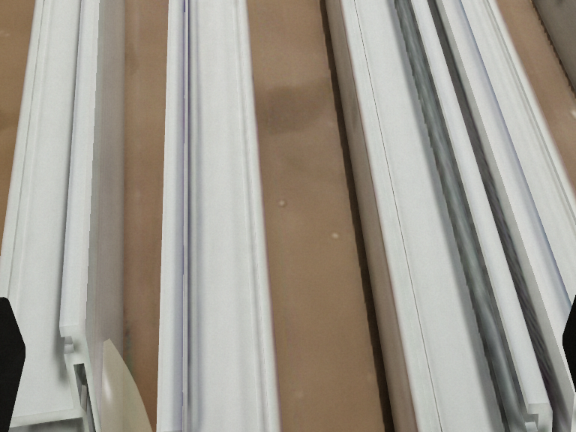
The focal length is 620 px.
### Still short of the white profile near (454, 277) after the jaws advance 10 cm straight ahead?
No

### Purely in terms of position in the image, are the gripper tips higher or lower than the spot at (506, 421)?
The gripper tips are higher in the image.

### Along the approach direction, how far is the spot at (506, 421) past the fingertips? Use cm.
Looks like 3.6 cm.

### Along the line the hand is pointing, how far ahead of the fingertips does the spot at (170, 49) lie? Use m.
That'd be 0.160 m.

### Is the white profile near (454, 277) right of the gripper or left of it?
Going by the photo, right.

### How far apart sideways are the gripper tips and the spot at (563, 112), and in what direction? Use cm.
About 13.7 cm to the right.

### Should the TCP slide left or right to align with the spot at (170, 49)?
left

